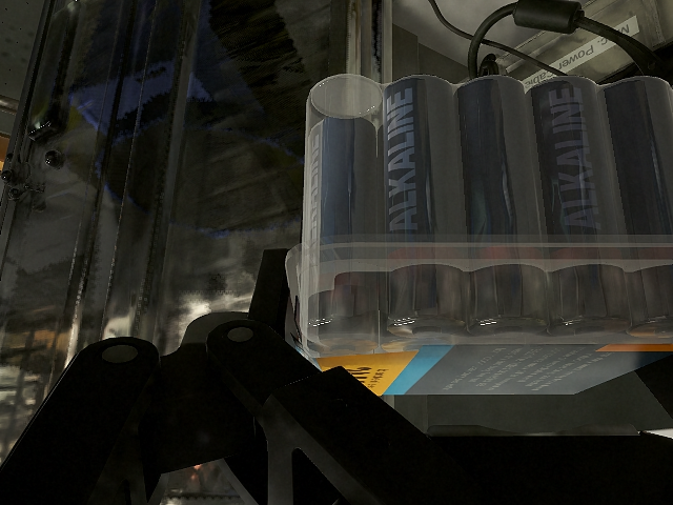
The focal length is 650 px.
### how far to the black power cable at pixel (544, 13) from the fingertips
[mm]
My estimate: 252 mm.

